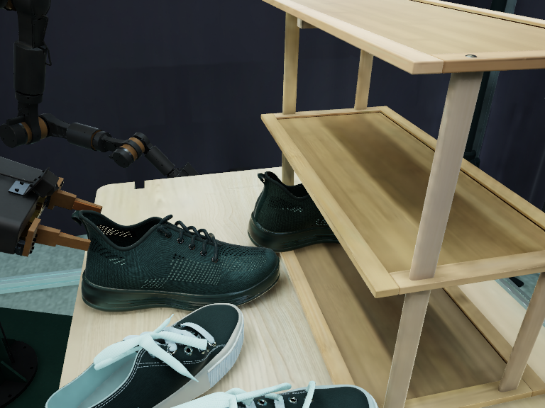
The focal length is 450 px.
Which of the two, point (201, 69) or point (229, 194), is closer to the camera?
point (229, 194)

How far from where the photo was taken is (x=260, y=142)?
2.179 metres

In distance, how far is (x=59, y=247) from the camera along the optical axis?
2.107 m

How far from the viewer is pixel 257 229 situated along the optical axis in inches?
27.43

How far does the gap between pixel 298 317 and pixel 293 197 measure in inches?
6.98

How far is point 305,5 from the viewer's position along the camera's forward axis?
1.875 feet

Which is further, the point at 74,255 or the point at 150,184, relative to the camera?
the point at 74,255

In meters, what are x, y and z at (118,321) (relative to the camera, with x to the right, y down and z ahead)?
(-0.199, 0.152, 0.588)

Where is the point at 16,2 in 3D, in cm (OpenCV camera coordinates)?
(-58.7, -46.3, 104.1)

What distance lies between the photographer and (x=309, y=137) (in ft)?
2.180

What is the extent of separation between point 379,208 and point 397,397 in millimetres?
188

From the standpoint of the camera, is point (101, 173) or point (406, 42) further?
point (101, 173)

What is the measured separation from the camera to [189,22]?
6.033ft

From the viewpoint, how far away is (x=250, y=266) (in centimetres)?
60.3

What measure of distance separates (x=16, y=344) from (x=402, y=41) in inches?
51.92

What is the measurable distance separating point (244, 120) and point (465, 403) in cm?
177.2

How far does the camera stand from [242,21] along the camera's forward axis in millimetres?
1893
